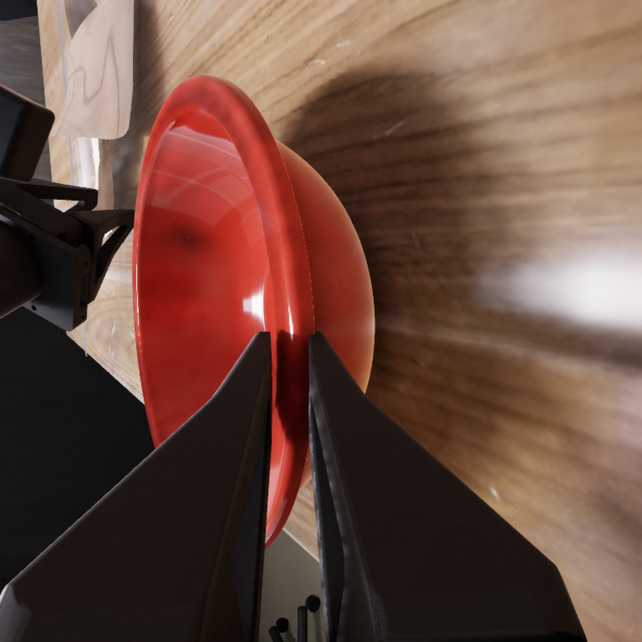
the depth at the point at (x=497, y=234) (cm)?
I'd say 13.0 cm.
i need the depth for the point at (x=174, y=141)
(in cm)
About 18.9 cm from the camera.
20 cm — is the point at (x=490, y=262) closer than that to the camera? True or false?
True.
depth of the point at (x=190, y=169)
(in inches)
8.1 in.
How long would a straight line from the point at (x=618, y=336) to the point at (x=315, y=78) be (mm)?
Around 142 mm, point to point.
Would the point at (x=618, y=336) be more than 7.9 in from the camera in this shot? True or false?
False.
